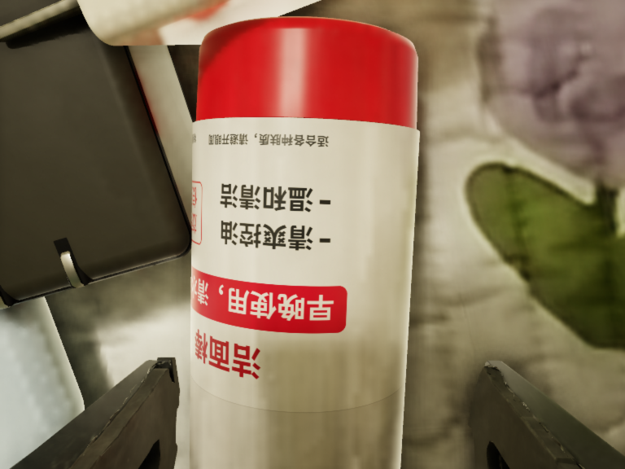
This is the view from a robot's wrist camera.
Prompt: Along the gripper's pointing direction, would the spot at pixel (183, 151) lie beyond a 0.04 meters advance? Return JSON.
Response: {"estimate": false}

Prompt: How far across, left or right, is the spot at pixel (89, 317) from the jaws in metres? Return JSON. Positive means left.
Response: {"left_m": 0.053}

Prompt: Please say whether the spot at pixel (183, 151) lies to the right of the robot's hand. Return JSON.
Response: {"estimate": false}

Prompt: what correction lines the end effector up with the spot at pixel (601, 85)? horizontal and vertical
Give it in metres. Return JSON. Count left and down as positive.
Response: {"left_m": -0.048, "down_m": -0.049}

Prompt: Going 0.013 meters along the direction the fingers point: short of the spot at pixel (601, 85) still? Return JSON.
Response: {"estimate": true}

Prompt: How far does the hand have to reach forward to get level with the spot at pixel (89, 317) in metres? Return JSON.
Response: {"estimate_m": 0.022}

